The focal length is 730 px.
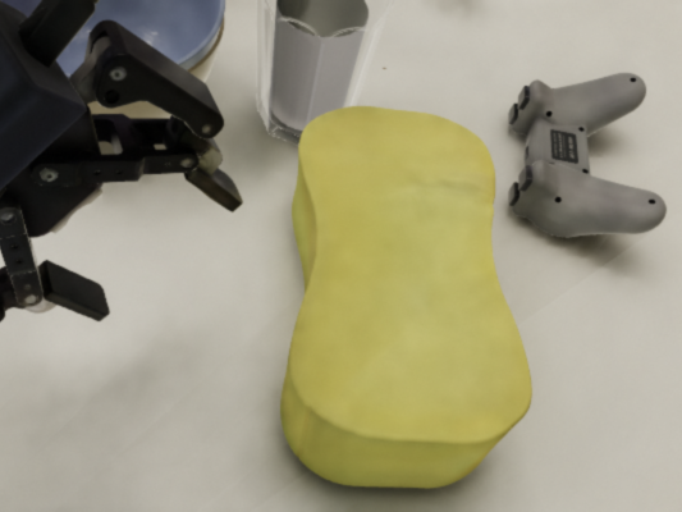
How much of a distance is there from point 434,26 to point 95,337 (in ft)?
1.28

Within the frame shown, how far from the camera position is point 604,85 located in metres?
0.55

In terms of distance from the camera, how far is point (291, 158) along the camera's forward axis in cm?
51.4

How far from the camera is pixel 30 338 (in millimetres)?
405

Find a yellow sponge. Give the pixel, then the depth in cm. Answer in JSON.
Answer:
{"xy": [403, 241], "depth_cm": 39.9}

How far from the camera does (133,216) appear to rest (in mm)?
464

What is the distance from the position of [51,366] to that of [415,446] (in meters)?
0.20

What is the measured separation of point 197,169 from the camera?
0.33 metres

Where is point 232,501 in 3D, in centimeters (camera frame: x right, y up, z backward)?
(-5.6, -12.7, -37.4)

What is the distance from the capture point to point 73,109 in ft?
0.59

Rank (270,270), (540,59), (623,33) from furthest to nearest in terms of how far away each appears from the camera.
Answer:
(623,33) → (540,59) → (270,270)

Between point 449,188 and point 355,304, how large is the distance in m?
0.10

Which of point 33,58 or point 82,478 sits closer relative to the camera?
point 33,58

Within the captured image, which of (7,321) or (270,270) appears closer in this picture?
(7,321)

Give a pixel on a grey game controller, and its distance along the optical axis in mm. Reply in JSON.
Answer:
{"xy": [563, 174], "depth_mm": 499}

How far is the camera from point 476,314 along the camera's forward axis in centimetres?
38.0

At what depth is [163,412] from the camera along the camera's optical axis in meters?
0.39

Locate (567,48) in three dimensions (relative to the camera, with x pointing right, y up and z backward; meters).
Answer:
(0.197, 0.181, -0.639)

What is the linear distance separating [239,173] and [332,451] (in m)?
0.22
